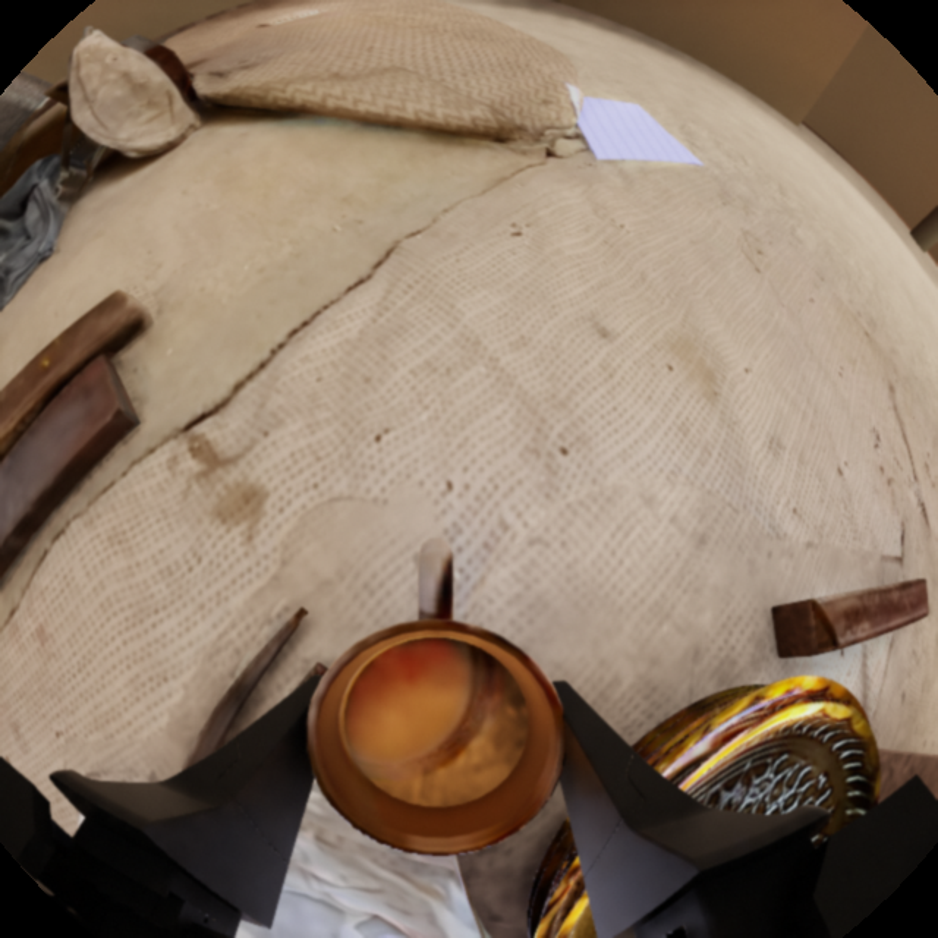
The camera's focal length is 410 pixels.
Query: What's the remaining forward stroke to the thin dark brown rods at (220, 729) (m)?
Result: The thin dark brown rods at (220, 729) is 0.018 m ahead.
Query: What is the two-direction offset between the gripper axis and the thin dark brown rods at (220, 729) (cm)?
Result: The in-plane displacement from the gripper axis to the thin dark brown rods at (220, 729) amounts to 10.2 cm left and 6.2 cm down.
